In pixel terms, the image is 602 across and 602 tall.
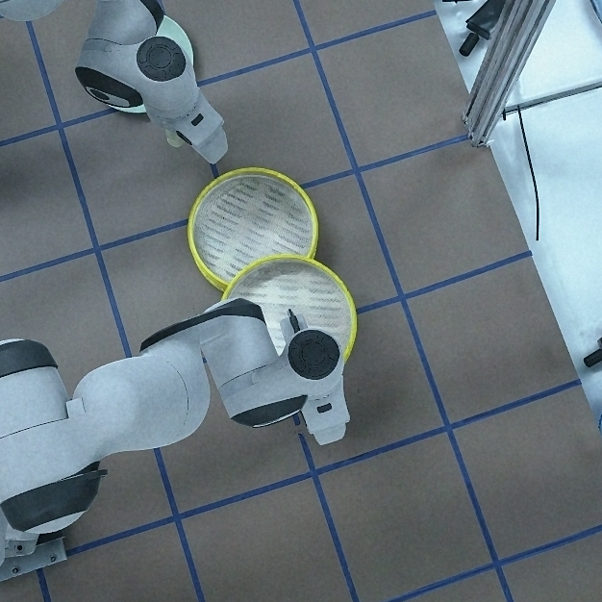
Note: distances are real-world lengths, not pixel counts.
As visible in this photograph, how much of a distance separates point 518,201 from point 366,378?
1.490 ft

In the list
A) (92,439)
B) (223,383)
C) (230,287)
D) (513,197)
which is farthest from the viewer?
(513,197)

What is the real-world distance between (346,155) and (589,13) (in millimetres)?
572

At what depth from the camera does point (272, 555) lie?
190.5 centimetres

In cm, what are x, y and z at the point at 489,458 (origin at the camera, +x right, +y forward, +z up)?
(31.6, 194.0, -26.4)

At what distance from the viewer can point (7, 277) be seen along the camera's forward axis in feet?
6.567

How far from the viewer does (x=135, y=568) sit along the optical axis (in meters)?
1.900

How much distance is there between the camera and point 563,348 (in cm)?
197.9

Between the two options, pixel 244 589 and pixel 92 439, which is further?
pixel 244 589

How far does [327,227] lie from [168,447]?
47.0cm

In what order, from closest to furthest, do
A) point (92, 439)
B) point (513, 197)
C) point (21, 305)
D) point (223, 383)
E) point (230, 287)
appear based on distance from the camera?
point (92, 439) < point (223, 383) < point (230, 287) < point (21, 305) < point (513, 197)

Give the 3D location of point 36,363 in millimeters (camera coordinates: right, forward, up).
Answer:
(-293, 1272, -70)

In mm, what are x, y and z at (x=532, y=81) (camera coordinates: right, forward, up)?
(437, 2168, 415)

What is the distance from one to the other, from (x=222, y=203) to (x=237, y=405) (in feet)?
1.774

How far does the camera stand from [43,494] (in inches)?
48.60

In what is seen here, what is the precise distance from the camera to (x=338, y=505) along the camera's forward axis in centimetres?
192.3

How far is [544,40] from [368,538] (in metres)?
0.994

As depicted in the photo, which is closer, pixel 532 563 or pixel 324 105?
pixel 532 563

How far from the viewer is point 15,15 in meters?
1.525

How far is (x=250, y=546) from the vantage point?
1908mm

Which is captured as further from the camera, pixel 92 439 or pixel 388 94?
pixel 388 94

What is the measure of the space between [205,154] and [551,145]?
0.696 meters

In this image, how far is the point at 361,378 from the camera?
196.7 cm
